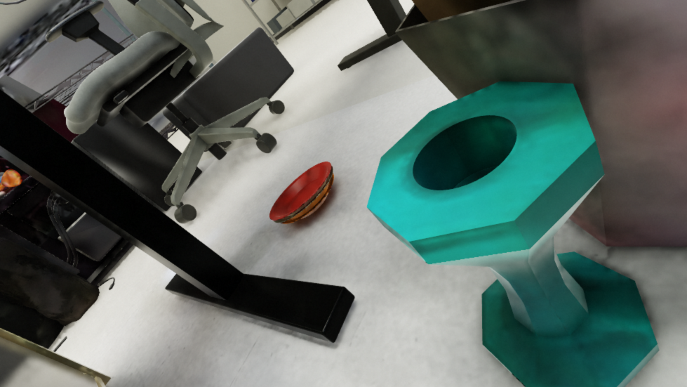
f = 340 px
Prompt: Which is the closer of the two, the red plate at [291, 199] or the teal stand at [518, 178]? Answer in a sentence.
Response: Of the red plate at [291, 199] and the teal stand at [518, 178], nearest the camera position is the teal stand.

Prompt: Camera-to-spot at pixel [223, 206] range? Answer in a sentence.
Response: Relative to the camera, the spot at pixel [223, 206] sits at a depth of 44.0 inches.

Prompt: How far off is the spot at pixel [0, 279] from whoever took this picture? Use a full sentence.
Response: The distance between the camera and the spot at pixel [0, 279] comes out to 44.2 inches.

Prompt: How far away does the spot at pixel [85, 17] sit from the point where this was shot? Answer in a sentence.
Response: From where the picture was taken, the spot at pixel [85, 17] is about 52.5 inches away.

